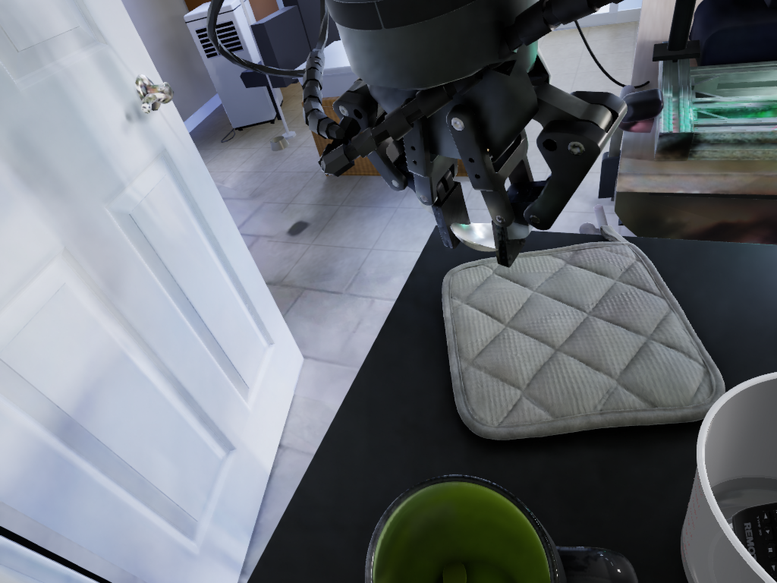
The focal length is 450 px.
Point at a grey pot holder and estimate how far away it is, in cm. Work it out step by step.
Pixel: (526, 344)
Edges: (447, 349), (687, 318)
Size in the image = √((687 − 447)² + (349 − 318)²) = 242 px
Physical size ≈ 20.9 cm
Depth = focal length × physical size ÷ size in the image = 450 × 20.9 ÷ 242 = 38.9 cm
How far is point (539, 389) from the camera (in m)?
0.366
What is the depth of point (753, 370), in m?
0.359
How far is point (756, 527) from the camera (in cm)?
25.6
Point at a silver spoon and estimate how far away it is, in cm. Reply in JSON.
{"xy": [470, 234], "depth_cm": 27.6}
